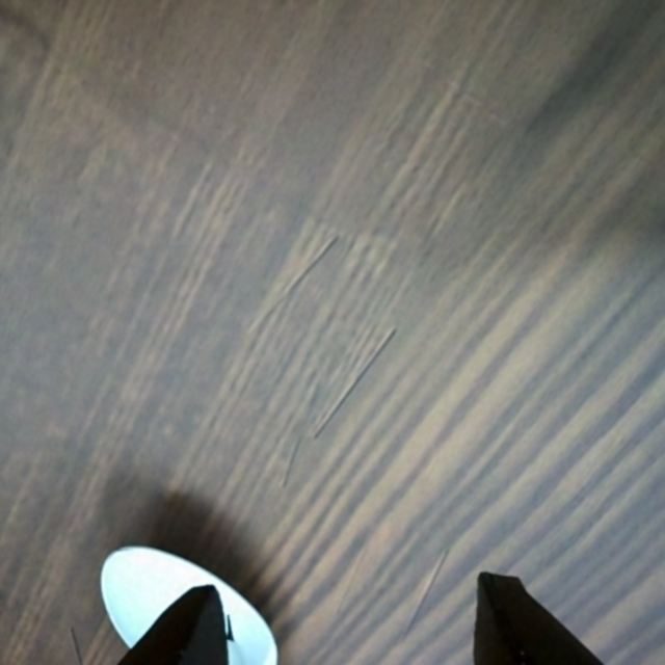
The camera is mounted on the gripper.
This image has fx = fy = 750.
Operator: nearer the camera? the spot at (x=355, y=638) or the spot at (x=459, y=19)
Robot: Going with the spot at (x=459, y=19).
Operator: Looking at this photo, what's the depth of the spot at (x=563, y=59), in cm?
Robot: 16cm, roughly.
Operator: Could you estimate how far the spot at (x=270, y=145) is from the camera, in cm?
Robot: Looks like 17cm.
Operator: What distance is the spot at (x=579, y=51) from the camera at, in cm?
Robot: It's roughly 15cm from the lens.
